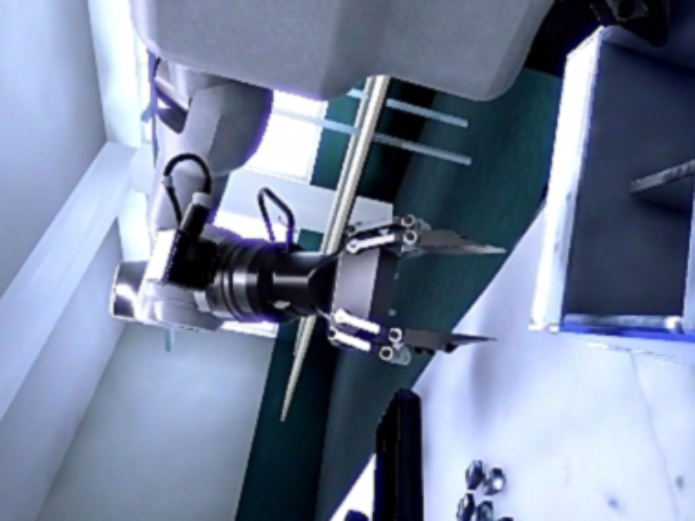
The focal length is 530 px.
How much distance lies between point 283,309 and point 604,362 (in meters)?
0.246

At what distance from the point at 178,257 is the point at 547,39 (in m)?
0.393

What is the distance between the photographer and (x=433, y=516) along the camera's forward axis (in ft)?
2.215

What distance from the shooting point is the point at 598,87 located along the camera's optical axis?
19.9 cm

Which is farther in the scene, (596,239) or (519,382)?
(519,382)

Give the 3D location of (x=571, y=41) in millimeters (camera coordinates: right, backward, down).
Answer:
(219, -493, -215)

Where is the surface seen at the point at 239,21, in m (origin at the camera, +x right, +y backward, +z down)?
(-0.096, -0.486, -0.216)

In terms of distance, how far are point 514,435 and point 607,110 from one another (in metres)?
0.382

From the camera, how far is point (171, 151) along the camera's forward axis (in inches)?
25.61

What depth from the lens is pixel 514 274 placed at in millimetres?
575

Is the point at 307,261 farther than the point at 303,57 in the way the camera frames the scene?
No

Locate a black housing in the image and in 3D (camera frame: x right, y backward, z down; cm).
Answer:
[391,501], at (6.8, -80.4, 35.9)

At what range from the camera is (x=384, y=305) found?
385mm

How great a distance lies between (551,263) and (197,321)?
1.177 feet

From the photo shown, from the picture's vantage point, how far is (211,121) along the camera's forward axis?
60.3 centimetres

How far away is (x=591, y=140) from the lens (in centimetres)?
19.7

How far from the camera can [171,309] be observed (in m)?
0.487

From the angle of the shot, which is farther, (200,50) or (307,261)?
(200,50)
